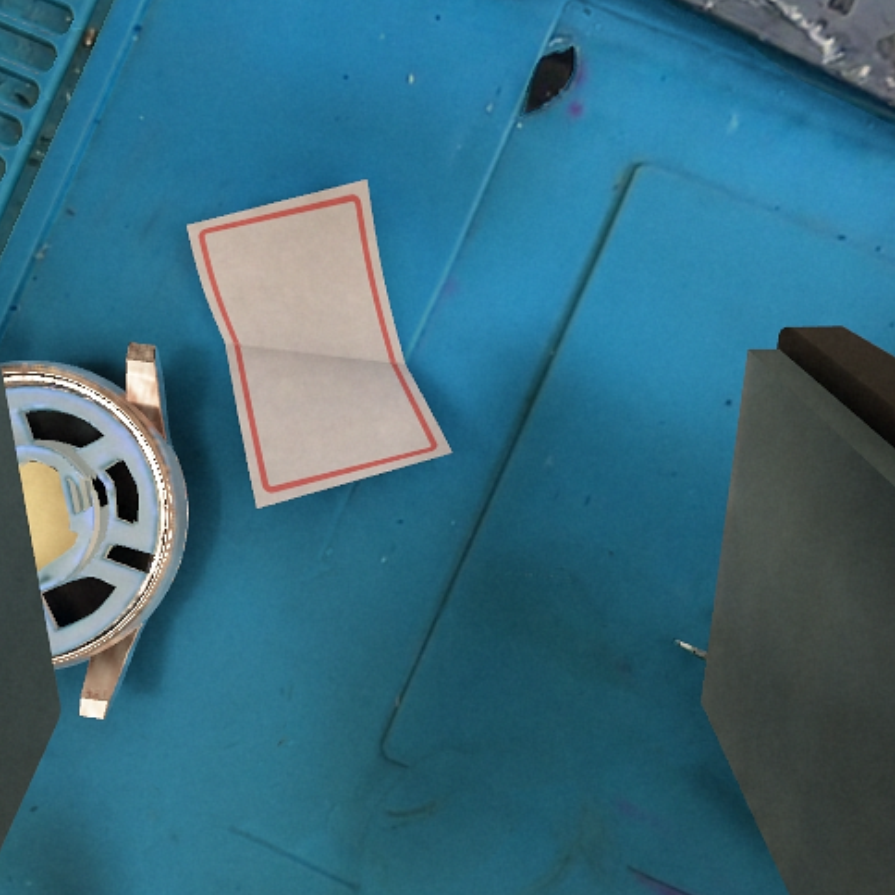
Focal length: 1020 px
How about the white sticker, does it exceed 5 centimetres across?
No.
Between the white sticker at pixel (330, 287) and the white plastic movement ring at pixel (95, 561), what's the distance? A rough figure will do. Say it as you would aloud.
Five centimetres.
